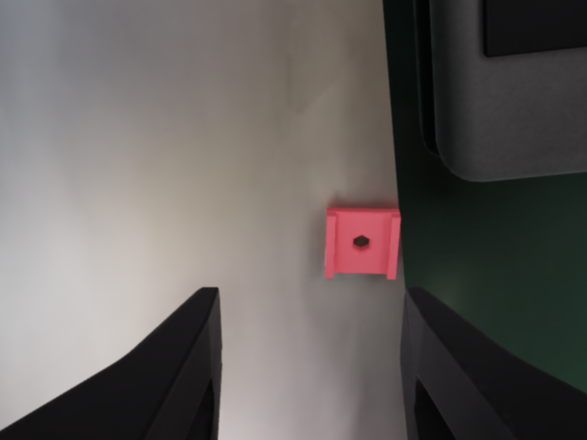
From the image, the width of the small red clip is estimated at 14 millimetres.
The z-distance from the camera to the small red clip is 155 millimetres.
